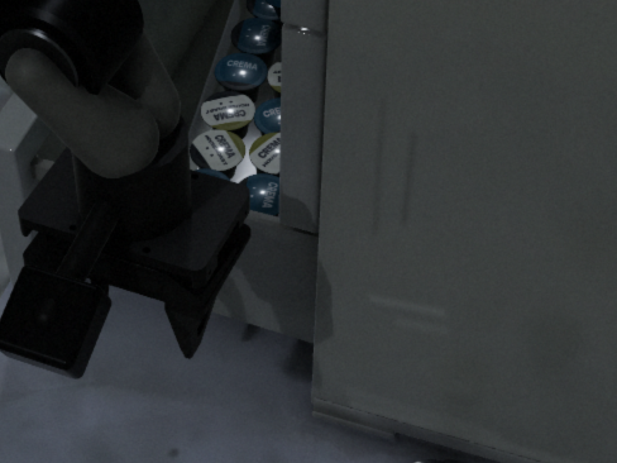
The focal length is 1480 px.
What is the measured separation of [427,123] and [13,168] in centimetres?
28.3

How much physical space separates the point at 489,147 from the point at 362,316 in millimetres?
176

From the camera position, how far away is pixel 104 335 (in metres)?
0.994

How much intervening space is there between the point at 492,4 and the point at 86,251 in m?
0.218

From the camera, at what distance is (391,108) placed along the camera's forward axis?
72.6 centimetres

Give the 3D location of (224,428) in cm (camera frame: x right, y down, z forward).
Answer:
(-5.4, 12.6, 95.1)

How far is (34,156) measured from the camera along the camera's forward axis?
0.901m

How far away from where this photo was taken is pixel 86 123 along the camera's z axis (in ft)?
2.198

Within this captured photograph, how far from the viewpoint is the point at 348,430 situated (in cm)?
95.2

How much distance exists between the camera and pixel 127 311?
1007 millimetres

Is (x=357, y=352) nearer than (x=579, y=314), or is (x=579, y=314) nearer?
(x=579, y=314)

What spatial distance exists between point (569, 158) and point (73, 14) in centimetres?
24.4

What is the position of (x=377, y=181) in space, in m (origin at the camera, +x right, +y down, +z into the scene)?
(0.036, -0.026, 0.770)

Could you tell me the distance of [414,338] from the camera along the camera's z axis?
0.864m

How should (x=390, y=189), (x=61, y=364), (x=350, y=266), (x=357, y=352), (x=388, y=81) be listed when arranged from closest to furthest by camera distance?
(x=61, y=364), (x=388, y=81), (x=390, y=189), (x=350, y=266), (x=357, y=352)

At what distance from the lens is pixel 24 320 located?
677mm

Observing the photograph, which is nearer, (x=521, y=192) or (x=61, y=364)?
(x=61, y=364)

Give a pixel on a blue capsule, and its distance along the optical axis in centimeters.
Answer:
(239, 71), 107.8 centimeters
